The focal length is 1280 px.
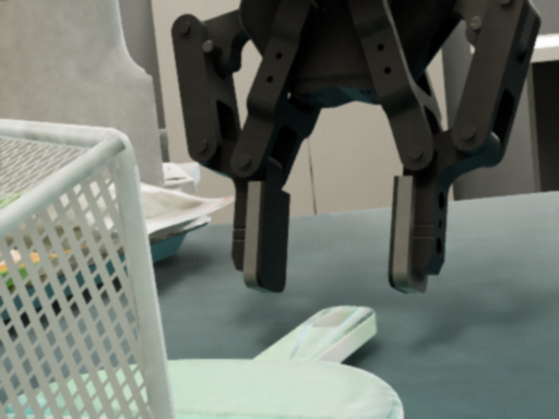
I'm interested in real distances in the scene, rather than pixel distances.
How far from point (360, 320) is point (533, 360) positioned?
0.060 metres

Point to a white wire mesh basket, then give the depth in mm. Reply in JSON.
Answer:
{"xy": [108, 152], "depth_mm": 251}

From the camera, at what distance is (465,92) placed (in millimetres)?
430

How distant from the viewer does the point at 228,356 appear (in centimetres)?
45.9

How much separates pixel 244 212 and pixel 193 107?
0.045 m

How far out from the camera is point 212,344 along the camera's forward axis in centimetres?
47.8

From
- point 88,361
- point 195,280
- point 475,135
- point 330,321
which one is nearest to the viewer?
point 88,361

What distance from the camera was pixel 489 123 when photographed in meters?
0.424

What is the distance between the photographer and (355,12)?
0.445 m

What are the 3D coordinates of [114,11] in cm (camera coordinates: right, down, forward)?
(-11.0, -13.2, 85.2)

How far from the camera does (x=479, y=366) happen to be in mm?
414

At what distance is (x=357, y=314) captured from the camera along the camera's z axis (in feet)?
1.461

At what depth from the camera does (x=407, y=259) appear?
427 mm

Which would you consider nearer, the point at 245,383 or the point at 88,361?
the point at 88,361

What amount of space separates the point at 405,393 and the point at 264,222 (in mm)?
91

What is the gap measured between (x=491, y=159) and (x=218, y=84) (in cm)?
10.9

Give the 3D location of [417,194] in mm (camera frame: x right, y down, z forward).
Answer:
(47, -5, 435)

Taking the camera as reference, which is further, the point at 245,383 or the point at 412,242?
the point at 412,242
